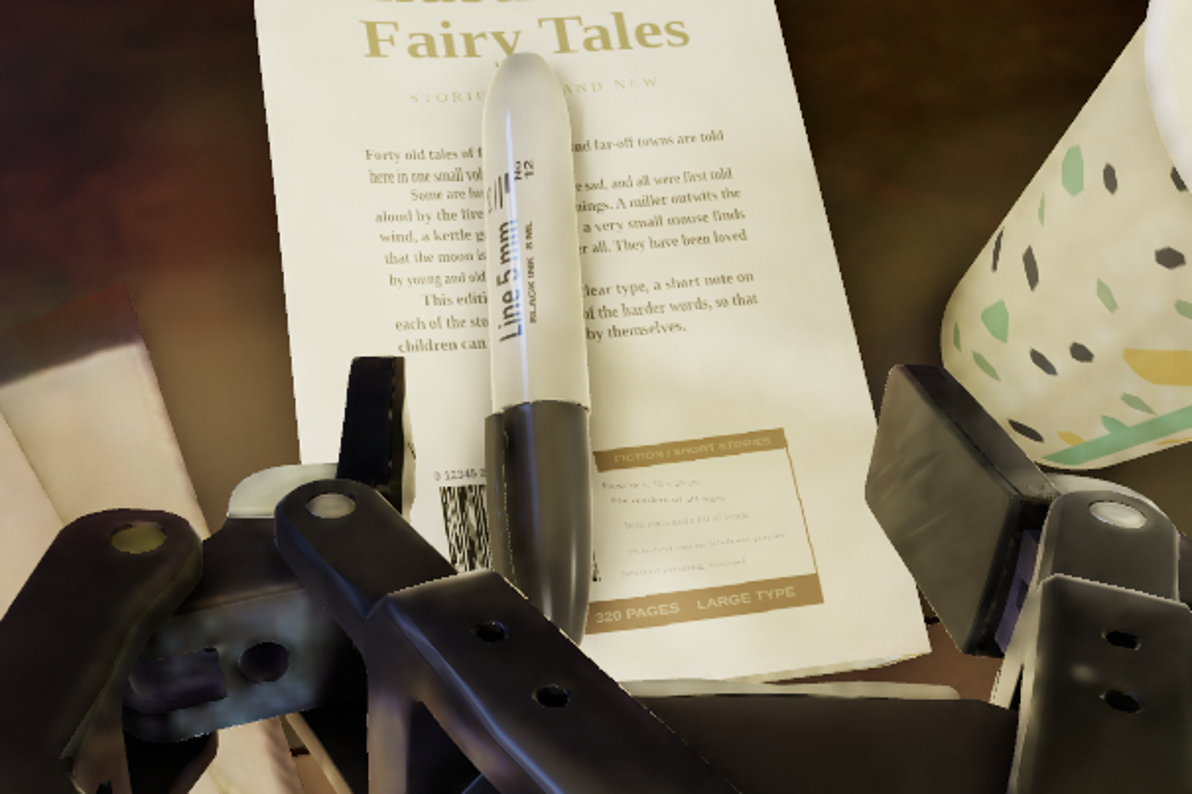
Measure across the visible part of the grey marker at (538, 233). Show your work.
Actual size: about 1.9 cm
Opposite edges: (487, 236), (577, 231)
Apparent size = sqrt((577 - 487)^2 + (236 - 231)^2) = 90 px
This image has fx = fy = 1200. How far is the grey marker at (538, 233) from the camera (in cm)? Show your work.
Depth = focal length * actual size / apparent size = 1200 * 1.9 / 90 = 25.3 cm
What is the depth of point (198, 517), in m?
0.276
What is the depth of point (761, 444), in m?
0.261
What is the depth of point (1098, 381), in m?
0.236
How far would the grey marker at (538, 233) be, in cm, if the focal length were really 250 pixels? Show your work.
Depth = focal length * actual size / apparent size = 250 * 1.9 / 90 = 5.3 cm
